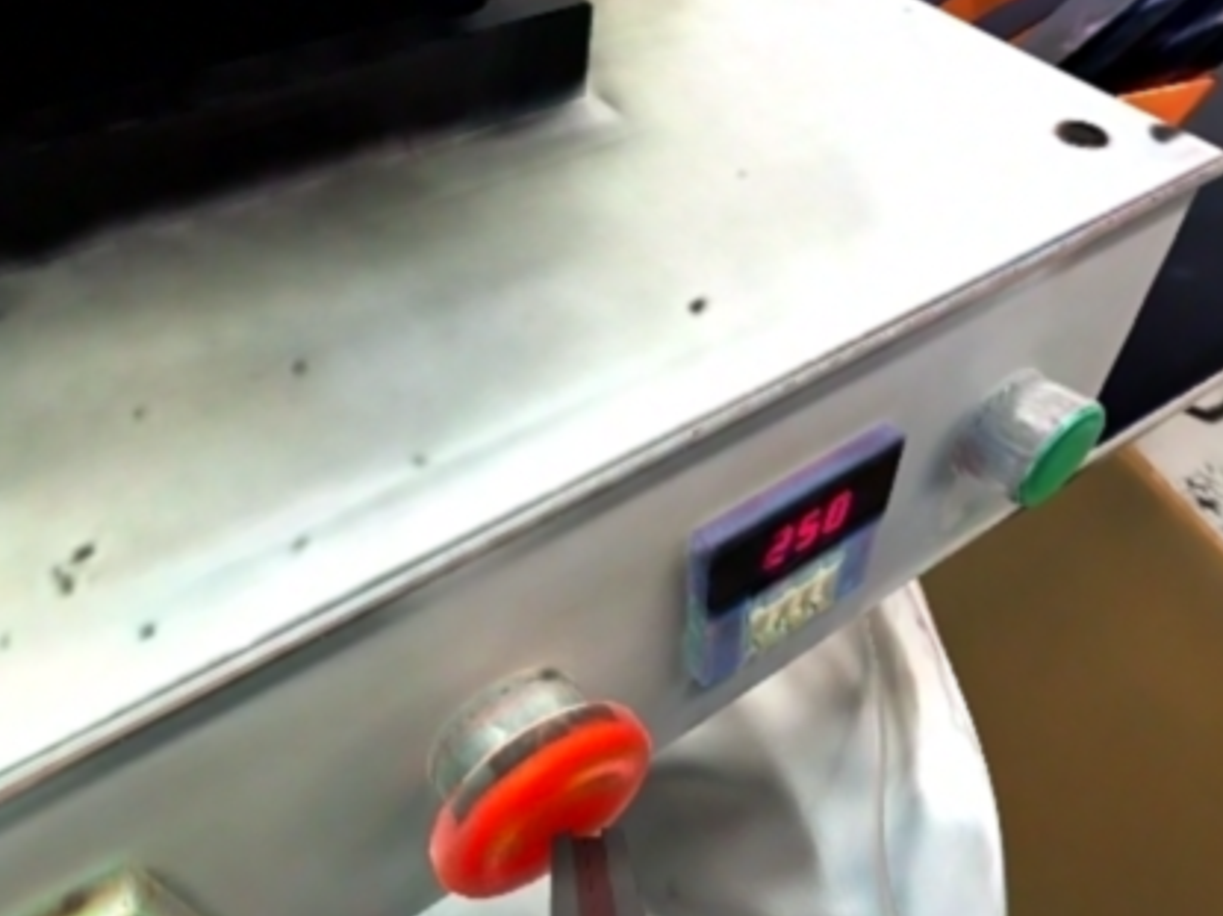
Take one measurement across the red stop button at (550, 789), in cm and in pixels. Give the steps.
Physical size ~ 3.9 cm
Endpoints: (439, 874), (639, 722)
Size in pixels = sqrt((639 - 439)**2 + (874 - 722)**2) = 251 px
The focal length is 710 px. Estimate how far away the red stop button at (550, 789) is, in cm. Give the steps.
Depth = focal length * physical size / size in pixels = 710 * 3.9 / 251 = 11.0 cm
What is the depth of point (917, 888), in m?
0.247
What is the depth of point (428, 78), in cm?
14.6
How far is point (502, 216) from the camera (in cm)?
14.2
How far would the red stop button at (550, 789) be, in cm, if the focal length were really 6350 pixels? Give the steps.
Depth = focal length * physical size / size in pixels = 6350 * 3.9 / 251 = 98.7 cm
